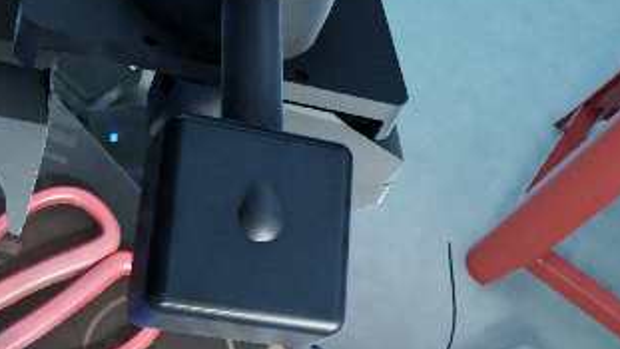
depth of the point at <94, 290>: 44 centimetres
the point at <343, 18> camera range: 29 centimetres
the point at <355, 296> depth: 142 centimetres
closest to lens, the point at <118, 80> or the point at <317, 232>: The point at <317, 232>
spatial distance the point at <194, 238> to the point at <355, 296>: 123 centimetres
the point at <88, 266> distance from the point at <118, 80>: 46 centimetres
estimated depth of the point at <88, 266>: 44 centimetres
